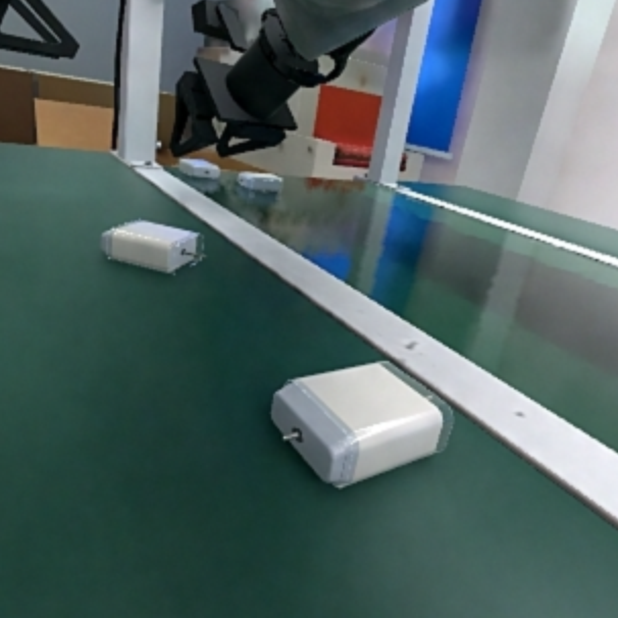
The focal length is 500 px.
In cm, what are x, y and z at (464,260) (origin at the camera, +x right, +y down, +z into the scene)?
(15.1, -4.8, 48.3)

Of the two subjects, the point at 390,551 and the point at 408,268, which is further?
the point at 408,268

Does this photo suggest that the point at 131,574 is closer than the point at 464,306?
Yes

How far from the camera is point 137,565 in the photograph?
12.7 cm

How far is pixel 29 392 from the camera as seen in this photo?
0.182 meters

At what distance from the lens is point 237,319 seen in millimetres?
268

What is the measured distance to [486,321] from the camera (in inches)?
13.23

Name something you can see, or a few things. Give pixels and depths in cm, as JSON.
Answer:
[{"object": "white rounded box", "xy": [166, 253], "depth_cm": 30.5}]

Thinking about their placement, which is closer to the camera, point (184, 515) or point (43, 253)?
point (184, 515)

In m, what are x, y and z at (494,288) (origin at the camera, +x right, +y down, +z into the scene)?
(0.153, -0.017, 0.410)

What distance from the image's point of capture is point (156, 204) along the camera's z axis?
474 millimetres

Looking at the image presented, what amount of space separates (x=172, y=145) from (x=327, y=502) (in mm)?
446

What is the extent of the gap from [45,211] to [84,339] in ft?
0.740

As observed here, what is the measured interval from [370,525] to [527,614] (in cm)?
4.5

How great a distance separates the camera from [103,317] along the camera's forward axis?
24.5 centimetres

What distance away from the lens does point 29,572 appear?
12.1 centimetres

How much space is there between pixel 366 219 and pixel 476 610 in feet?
1.628

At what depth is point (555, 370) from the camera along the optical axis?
11.09 inches
